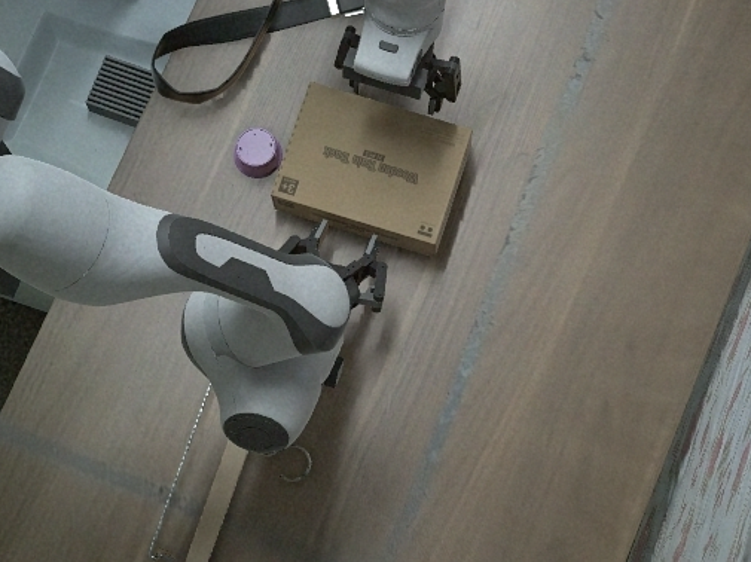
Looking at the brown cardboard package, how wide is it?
0.20 meters.

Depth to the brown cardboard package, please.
2.22 meters.

